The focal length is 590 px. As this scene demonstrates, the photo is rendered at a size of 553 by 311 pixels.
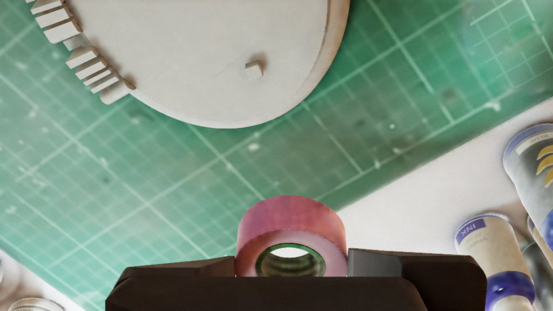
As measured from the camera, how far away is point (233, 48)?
237 millimetres

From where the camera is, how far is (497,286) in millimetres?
275

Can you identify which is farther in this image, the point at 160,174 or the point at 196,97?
the point at 160,174

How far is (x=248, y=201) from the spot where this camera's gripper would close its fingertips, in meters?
0.091

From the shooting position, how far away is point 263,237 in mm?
206

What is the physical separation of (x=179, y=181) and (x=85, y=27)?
9.3 cm

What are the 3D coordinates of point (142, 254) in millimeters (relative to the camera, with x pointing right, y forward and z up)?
(-74, 325, -54)

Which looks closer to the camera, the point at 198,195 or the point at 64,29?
the point at 64,29

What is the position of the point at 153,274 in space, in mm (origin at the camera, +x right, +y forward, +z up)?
(-29, 138, -28)

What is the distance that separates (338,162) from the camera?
0.947 ft

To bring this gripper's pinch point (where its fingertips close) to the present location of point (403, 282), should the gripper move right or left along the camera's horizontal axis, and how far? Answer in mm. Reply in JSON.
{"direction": "right", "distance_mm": 24}

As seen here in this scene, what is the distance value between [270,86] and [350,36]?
4.0 cm

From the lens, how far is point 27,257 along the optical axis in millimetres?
327

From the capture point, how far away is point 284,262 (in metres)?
0.235

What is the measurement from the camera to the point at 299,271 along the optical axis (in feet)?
0.750

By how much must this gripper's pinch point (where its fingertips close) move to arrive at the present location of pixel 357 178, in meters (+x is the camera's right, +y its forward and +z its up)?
(0.035, 0.078, 0.030)

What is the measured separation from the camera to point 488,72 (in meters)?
0.260

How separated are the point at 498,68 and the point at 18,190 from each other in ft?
0.782

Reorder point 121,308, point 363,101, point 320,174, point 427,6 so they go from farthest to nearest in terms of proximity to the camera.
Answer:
point 320,174
point 363,101
point 427,6
point 121,308

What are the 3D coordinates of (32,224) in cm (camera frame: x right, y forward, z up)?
(-12.9, 31.3, -3.7)

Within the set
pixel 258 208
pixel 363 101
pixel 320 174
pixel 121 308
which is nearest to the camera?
pixel 121 308

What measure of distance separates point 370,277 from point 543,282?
0.205 metres

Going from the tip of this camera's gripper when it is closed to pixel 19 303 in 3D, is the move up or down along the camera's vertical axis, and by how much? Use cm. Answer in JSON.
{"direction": "down", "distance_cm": 4.5}

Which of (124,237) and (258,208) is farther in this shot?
(124,237)

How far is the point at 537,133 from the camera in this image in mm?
272

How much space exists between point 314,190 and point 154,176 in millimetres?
80
